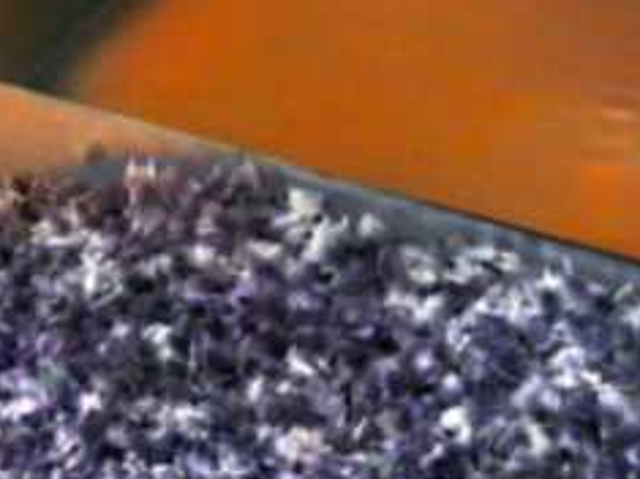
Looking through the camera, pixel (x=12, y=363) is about 107.4 cm away.
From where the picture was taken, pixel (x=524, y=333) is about 101.7 cm away.
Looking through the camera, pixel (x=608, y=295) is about 101.9 cm away.
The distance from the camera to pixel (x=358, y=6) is 165.8 cm.
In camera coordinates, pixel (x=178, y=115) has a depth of 161.4 cm.
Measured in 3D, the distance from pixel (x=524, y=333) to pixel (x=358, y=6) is 65.0 cm.
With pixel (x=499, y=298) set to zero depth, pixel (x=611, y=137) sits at 56.4 cm.
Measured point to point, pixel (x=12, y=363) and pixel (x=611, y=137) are 53.9 cm apart.
